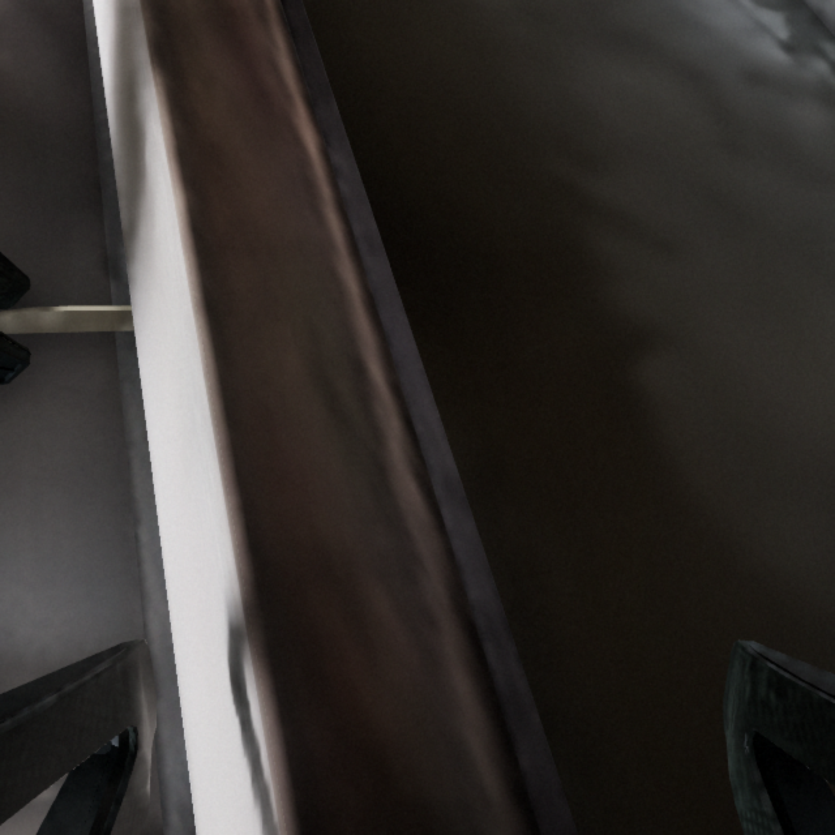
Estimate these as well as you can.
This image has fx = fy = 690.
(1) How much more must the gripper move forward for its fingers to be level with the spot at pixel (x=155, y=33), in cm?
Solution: About 8.8 centimeters.
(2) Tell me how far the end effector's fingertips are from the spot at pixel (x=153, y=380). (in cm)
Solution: About 11.4 centimeters.
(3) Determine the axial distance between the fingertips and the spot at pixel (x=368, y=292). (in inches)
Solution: About 2.2 inches.
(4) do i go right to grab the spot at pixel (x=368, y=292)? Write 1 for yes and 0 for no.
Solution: 0
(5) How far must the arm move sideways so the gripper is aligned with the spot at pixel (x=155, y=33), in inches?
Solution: 2.4 inches left.
